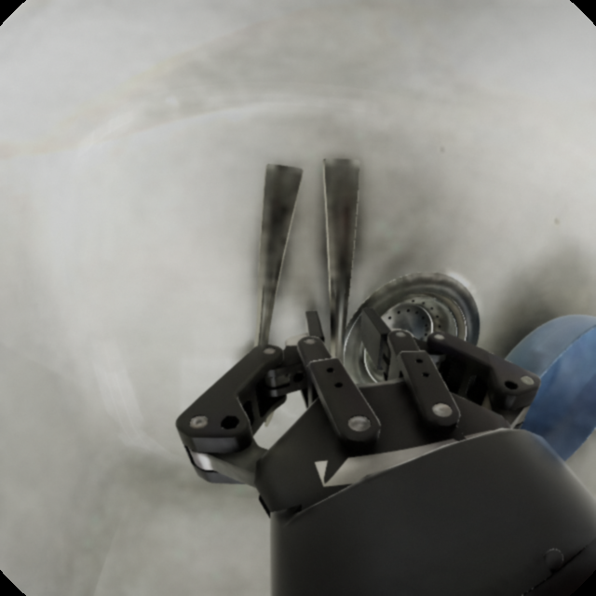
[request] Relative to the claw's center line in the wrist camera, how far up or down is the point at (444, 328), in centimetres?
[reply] Down: 1.8 cm.
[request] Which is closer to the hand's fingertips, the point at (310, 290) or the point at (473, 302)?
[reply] The point at (310, 290).
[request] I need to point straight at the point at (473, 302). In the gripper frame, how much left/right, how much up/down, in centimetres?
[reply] Right: 10.4 cm and up: 1.1 cm.
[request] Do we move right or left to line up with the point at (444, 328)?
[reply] Right.
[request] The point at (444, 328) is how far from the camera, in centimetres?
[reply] Approximately 20.2 cm.
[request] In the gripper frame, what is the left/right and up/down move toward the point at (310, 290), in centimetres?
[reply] Left: 1.8 cm and up: 2.1 cm.
